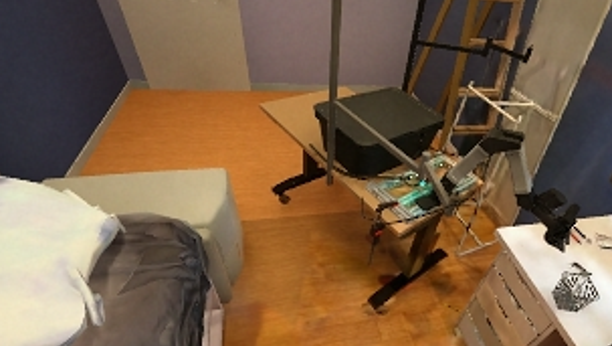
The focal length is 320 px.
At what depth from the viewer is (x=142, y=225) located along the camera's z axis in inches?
46.40

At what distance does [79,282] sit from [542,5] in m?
2.097

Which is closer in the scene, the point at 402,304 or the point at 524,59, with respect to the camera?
the point at 524,59

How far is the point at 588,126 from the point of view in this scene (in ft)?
4.722

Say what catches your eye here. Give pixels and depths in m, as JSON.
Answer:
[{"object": "desk drawer", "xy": [530, 302], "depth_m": 1.007}, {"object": "white rectangular panel", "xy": [538, 98], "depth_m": 1.545}]

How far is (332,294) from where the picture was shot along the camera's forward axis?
5.901 ft

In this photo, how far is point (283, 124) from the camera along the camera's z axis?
1855 millimetres

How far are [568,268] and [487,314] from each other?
0.433 m

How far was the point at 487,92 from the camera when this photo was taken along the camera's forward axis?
2.086 metres

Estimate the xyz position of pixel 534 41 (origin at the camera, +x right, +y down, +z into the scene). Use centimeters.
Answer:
(121.9, -69.2, 151.7)

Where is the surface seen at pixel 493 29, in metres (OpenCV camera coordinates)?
(1.435, -1.067, 2.231)

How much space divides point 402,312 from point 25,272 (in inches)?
60.11

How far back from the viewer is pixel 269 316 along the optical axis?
5.662 feet

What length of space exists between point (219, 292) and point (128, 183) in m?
0.675

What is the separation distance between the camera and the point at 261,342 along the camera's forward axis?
161.8 cm

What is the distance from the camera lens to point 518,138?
97.3 centimetres
